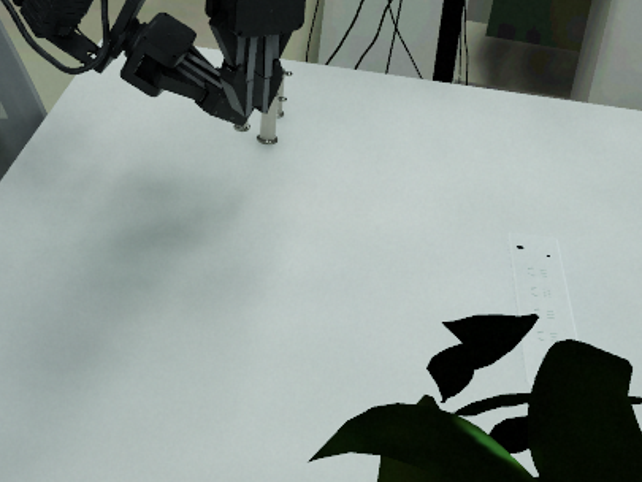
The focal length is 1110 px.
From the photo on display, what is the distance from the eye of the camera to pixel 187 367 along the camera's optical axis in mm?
1013

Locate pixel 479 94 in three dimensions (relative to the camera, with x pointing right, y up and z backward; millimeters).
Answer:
(236, 217, -1646)

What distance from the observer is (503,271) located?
1208 millimetres

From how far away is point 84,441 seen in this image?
0.917 meters

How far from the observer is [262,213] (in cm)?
126.9

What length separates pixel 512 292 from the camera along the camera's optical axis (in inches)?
46.19

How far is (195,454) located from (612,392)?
46.9 centimetres

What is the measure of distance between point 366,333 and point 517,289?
0.192 m

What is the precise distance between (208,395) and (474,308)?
1.011 ft

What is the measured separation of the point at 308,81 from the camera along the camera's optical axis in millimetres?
1614

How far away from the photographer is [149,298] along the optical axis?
1.101m

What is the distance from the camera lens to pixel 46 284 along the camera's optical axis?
1.107 metres

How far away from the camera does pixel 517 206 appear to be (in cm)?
134.6

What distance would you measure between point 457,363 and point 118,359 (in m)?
0.559

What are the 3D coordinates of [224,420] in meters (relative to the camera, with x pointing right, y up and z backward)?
(-0.081, -0.153, -0.952)

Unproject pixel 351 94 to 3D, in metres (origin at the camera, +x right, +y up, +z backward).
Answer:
(0.045, 0.207, -1.592)
